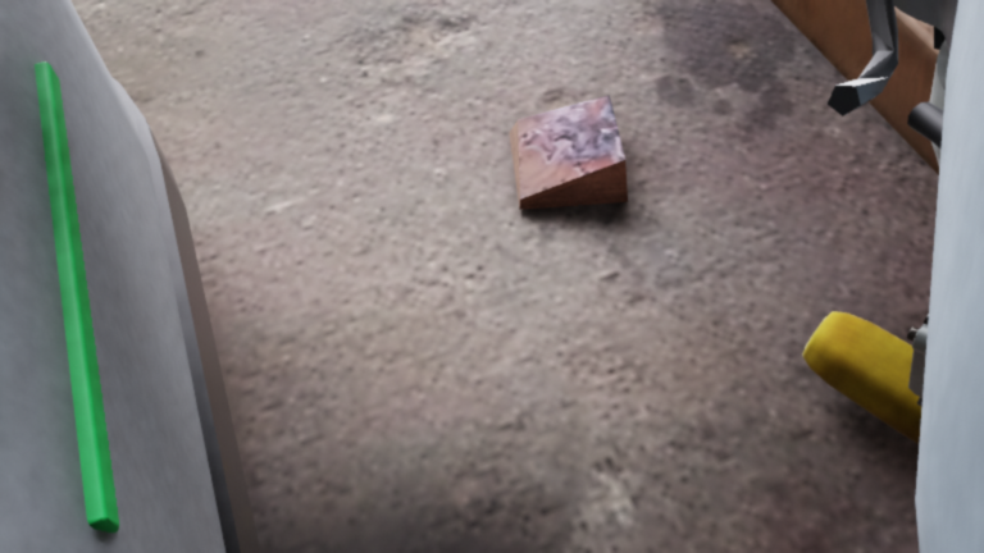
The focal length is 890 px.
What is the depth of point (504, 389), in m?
0.454
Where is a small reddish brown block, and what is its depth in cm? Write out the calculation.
Location: (555, 160)
Opposite edges: (512, 162), (622, 147)
Apparent size = sqrt((622 - 512)^2 + (162 - 147)^2) = 111 px
Physical size ≈ 6.6 cm
Distance = focal length * physical size / apparent size = 890 * 6.6 / 111 = 52.9 cm
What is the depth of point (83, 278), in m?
0.249
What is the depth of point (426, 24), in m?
0.598
